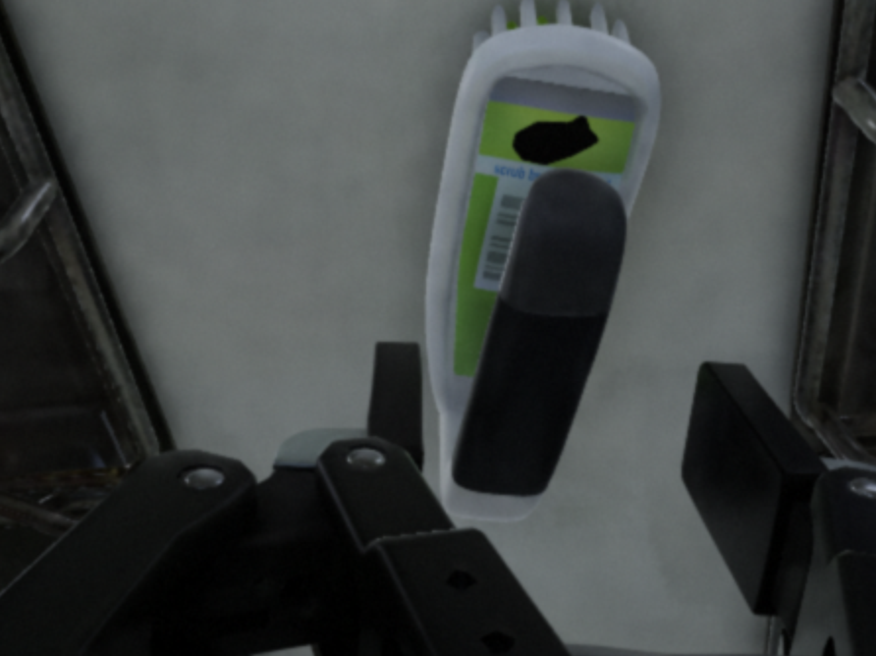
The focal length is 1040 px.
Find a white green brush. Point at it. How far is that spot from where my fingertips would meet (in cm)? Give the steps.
Where the fingertips would meet: pixel (547, 403), depth ≈ 17.1 cm
White green brush: pixel (562, 197), depth ≈ 16.9 cm
Forward = object depth − fingertip depth = 16.9 − 17.1 = -0.2 cm
Right of the fingertips ≈ 0.2 cm
Down from the fingertips ≈ -3.4 cm
Distance = √(forward² + right² + down²) = √((-0.2)² + 0.2² + (-3.4)²) = 3.4 cm
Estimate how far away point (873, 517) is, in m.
0.12
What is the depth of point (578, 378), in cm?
18.8
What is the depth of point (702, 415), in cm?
16.3
